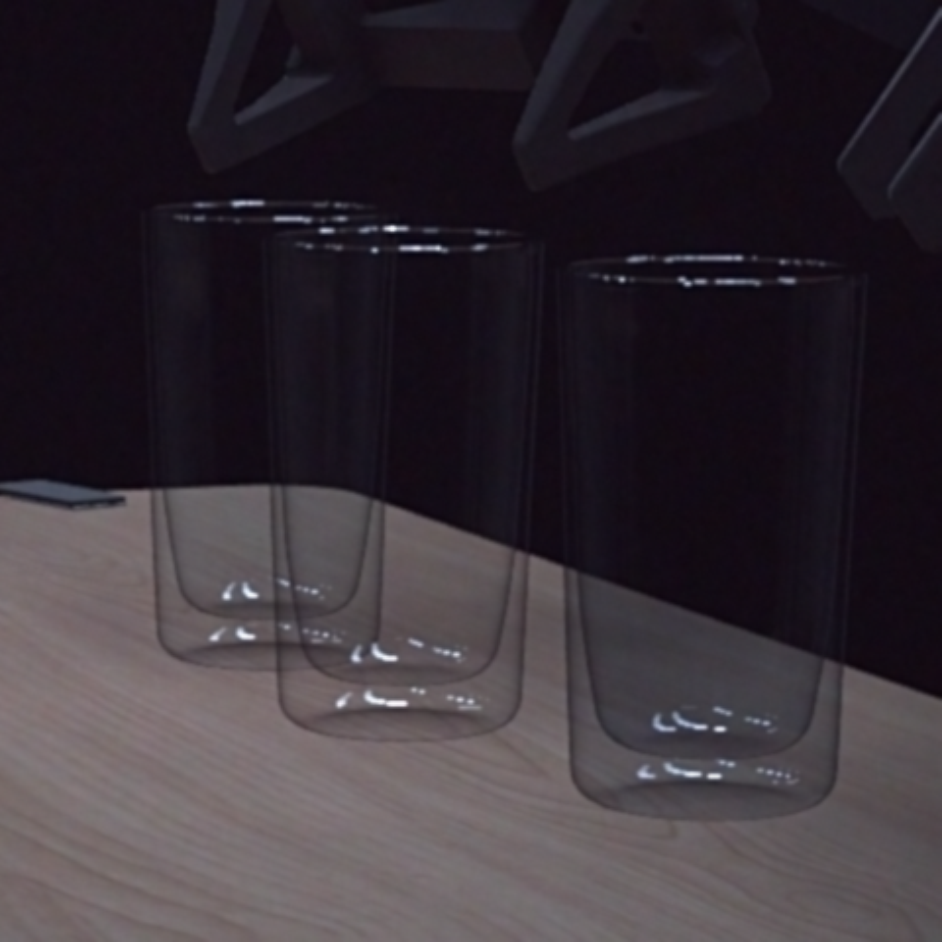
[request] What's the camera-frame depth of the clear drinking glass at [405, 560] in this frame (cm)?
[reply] around 95.3 cm
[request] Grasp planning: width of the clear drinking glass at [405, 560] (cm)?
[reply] around 5.8 cm
